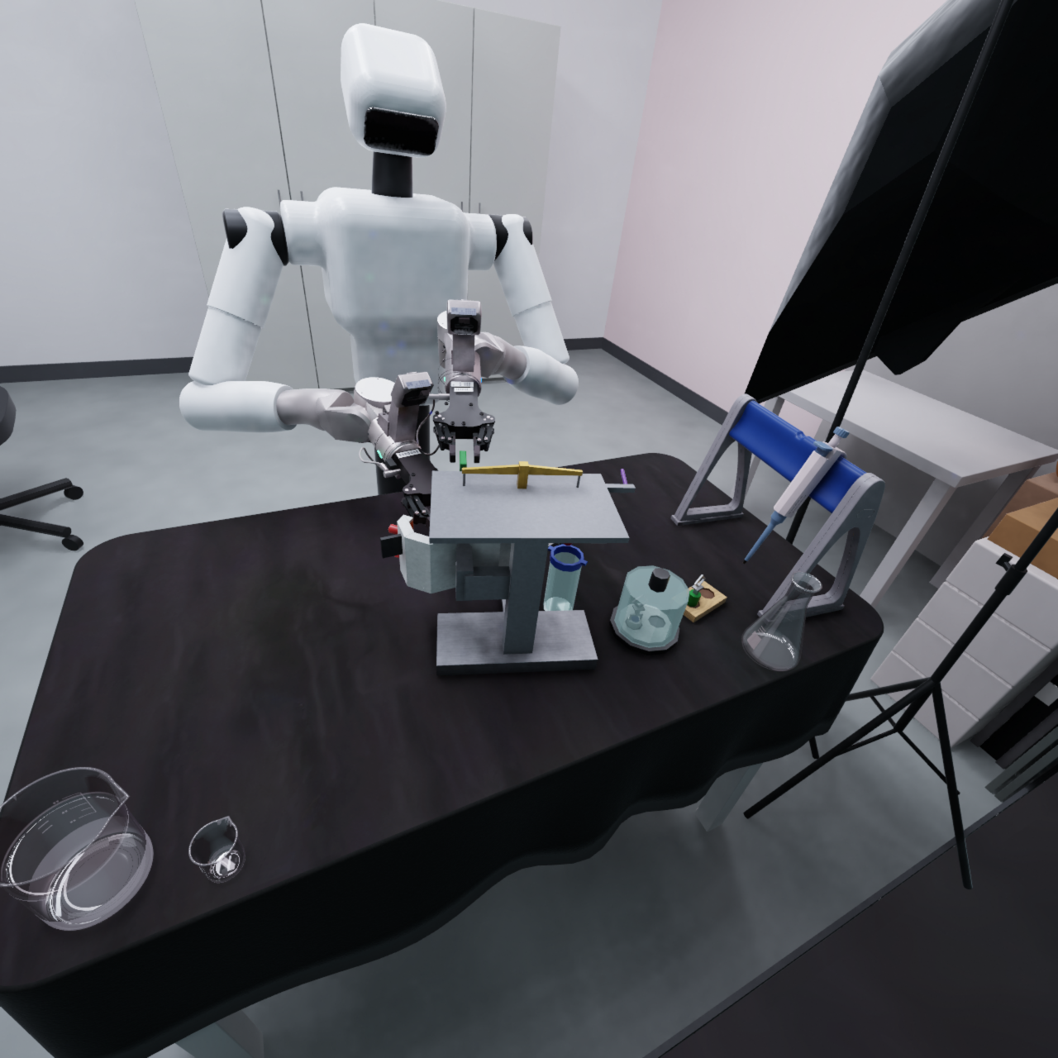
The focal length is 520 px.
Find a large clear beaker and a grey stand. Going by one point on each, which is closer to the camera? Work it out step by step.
Large clear beaker: pixel (105, 850), depth ≈ 43.2 cm
Grey stand: pixel (500, 522), depth ≈ 61.7 cm
Comparison: 43.2 < 61.7
Closer: large clear beaker
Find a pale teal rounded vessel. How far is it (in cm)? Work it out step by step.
Location: (654, 609)
Edges: (641, 645), (663, 568)
Size in pixels = √((663 - 641)² + (645 - 568)²) = 80 px
Real size ≈ 11.8 cm
Depth = focal length × real size / size in pixels = 520 × 11.8 / 80 = 76.7 cm
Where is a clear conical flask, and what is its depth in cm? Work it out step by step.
Location: (788, 624)
Edges: (764, 667), (793, 572)
Size in pixels = √((793 - 764)² + (667 - 572)²) = 99 px
Real size ≈ 14.9 cm
Depth = focal length × real size / size in pixels = 520 × 14.9 / 99 = 78.3 cm
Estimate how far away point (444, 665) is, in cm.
69.2
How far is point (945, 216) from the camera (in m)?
1.007
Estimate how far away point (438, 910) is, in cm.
66.6
